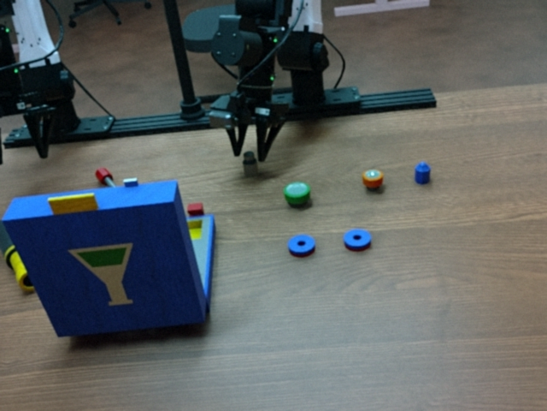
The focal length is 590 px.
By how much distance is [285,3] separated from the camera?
911mm

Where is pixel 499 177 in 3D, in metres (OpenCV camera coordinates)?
(0.357, -0.044, 0.930)

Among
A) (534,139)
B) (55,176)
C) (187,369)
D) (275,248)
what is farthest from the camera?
(55,176)

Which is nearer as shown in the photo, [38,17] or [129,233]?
[129,233]

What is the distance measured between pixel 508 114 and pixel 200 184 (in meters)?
0.583

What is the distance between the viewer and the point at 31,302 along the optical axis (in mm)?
811

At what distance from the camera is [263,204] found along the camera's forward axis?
3.091 ft

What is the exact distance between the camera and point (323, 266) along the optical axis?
31.69 inches

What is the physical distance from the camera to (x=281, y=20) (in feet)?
3.025

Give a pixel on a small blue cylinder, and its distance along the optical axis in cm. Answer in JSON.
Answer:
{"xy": [425, 175], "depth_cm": 92.6}

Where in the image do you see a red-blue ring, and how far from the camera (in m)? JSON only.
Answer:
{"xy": [297, 246], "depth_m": 0.828}

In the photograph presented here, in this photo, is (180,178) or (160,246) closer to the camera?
(160,246)

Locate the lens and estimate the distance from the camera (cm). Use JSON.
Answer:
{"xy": [296, 199], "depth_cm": 90.3}

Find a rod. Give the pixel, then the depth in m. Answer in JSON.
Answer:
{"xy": [104, 173], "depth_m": 1.032}

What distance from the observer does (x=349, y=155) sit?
3.396 feet

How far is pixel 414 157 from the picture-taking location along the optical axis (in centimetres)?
100.7

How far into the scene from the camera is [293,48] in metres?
1.065

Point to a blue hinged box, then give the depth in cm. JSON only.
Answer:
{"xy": [79, 281], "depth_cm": 66.2}

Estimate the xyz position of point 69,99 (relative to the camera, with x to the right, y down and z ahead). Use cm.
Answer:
(-40.5, -21.0, 117.0)

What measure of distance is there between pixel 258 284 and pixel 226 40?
0.362m

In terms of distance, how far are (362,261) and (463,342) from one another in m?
0.181

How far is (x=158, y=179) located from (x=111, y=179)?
83 mm

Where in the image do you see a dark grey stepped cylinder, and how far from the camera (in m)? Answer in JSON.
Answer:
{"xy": [254, 170], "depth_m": 1.003}
